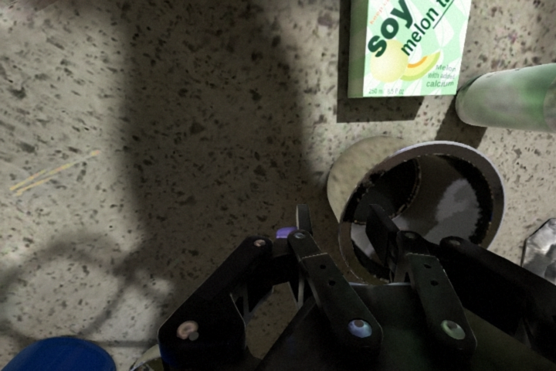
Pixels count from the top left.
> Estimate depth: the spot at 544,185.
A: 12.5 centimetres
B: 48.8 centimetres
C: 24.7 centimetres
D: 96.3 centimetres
C
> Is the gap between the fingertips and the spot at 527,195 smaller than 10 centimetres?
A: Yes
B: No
B
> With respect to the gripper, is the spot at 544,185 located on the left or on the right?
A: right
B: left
A
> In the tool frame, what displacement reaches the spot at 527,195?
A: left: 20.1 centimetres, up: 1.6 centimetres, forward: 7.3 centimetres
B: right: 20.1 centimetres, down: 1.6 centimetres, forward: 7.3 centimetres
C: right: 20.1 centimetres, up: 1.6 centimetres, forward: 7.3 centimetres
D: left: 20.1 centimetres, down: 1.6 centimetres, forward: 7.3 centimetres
B
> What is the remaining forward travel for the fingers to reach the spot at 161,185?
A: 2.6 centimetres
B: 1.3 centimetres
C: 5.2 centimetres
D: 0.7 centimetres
C
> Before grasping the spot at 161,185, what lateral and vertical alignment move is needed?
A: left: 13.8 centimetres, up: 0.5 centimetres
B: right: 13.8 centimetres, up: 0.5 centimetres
A
